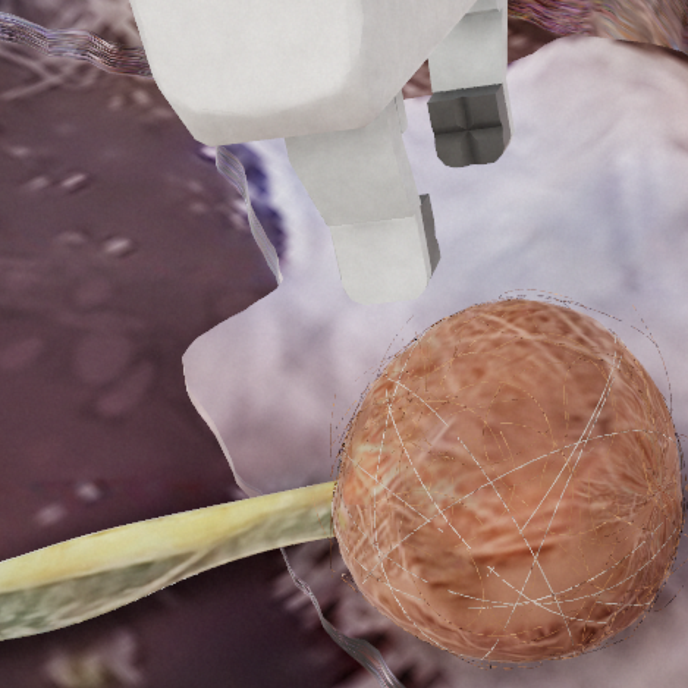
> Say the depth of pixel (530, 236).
20.8 inches
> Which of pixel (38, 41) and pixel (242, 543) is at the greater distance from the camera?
pixel (38, 41)
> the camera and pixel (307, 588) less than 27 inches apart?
yes
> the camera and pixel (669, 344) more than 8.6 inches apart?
yes
